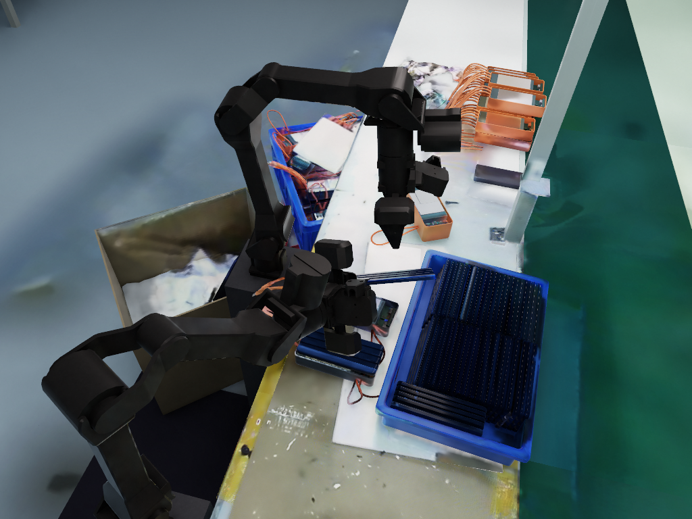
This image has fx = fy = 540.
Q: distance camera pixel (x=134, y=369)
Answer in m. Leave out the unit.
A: 1.79
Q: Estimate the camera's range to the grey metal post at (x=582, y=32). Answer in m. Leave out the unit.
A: 0.89
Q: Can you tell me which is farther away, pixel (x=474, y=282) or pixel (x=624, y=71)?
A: pixel (x=624, y=71)
